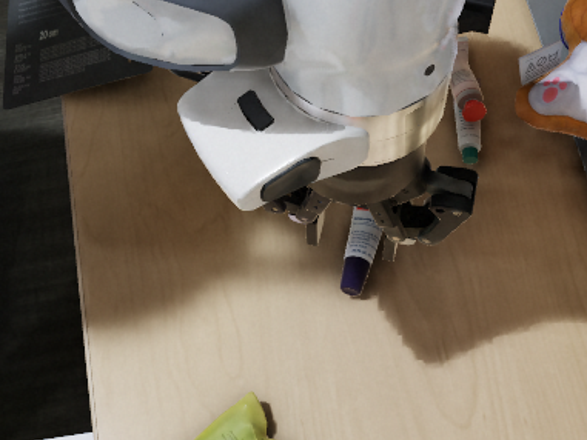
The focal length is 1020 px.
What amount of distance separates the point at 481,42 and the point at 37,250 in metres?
0.972

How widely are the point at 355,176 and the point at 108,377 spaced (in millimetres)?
245

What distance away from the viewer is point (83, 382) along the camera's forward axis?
1.458 meters

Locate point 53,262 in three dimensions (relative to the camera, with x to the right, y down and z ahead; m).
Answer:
(-0.358, 0.063, 1.539)

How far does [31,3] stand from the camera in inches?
31.35

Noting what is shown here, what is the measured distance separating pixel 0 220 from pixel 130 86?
0.889m

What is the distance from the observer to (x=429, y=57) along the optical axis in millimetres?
434

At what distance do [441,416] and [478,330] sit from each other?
62 mm

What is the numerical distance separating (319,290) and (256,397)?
0.087 metres

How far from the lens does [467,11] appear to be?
1.744 ft

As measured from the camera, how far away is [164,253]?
696 mm

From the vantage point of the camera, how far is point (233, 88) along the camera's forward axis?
47.9cm

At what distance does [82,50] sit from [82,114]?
0.051 metres

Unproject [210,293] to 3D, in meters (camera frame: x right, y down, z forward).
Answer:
(-0.055, 0.048, 0.681)

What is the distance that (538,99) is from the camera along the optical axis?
2.163 ft

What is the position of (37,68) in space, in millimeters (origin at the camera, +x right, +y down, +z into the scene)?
(-191, -114, 770)

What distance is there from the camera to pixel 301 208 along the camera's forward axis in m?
0.621

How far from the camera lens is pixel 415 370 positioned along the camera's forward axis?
64.9 cm

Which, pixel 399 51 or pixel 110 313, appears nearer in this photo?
pixel 399 51
